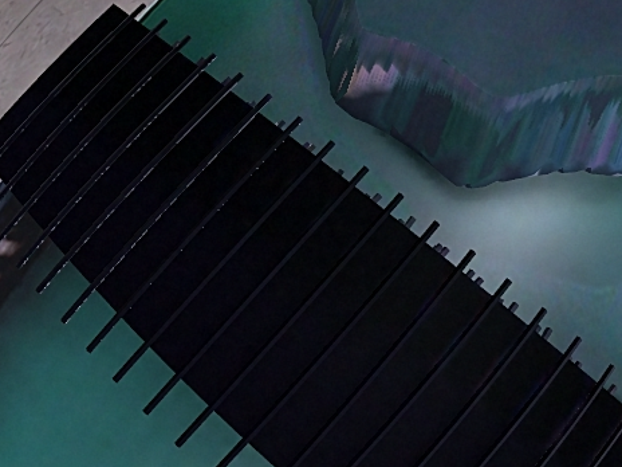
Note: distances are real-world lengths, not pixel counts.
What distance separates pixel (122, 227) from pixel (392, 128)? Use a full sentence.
Taking depth into account, pixel (122, 227) and pixel (392, 128) are 129 millimetres apart.
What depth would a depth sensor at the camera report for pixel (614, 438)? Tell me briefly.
The depth of pixel (614, 438) is 133 millimetres.
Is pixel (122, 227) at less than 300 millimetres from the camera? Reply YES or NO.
YES
